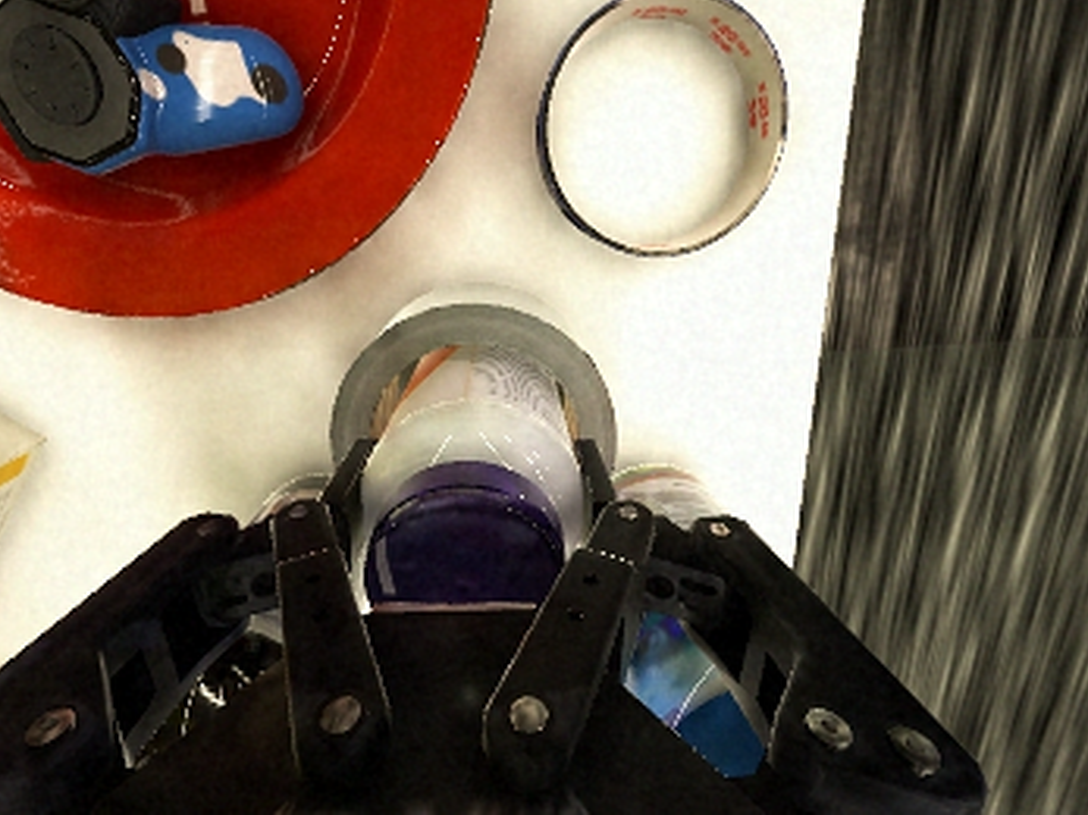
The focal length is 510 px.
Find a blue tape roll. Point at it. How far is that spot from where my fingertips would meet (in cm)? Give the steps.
Where the fingertips would meet: at (476, 457), depth ~ 16.8 cm
Blue tape roll: at (728, 29), depth ~ 17.7 cm
Ahead = object depth - fingertip depth = 17.7 - 16.8 = 0.9 cm
Right of the fingertips ~ 8.6 cm
Down from the fingertips ~ -14.5 cm
Straight-line distance = sqrt(ahead**2 + right**2 + down**2) = sqrt(0.9**2 + 8.6**2 + (-14.5)**2) = 16.9 cm
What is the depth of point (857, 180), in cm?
90.4
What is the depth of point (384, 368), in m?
0.174
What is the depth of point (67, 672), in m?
0.077
